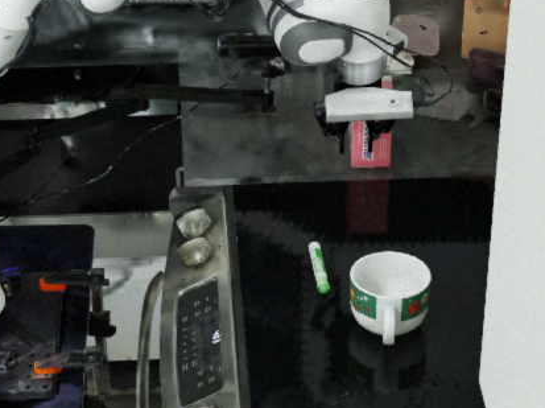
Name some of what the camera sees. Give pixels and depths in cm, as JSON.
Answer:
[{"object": "stove knob", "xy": [192, 252], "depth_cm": 296.9}, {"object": "oven", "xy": [153, 287], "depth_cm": 315.6}]

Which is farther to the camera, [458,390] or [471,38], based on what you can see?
[471,38]

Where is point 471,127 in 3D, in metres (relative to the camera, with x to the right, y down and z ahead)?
(0.358, -0.138, 3.301)

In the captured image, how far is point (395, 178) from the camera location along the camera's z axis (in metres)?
3.16

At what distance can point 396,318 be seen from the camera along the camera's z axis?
8.961 ft

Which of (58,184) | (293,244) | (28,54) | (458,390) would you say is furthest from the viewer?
(58,184)

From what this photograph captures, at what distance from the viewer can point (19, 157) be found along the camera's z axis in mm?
3161

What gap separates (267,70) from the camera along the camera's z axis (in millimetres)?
3222

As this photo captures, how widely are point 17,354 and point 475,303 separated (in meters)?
0.71

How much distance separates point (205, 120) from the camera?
332.0 centimetres

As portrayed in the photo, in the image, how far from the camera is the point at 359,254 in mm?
2960

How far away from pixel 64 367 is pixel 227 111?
0.74 meters

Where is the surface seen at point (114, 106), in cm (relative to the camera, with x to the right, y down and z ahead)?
(-28.2, -17.4, 326.3)

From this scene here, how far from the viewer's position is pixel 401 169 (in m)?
3.18

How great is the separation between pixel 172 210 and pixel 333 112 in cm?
45.7

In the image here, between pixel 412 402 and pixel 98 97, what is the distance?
1.30 metres

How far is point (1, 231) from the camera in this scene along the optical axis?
307.7cm

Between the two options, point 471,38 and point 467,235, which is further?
point 471,38
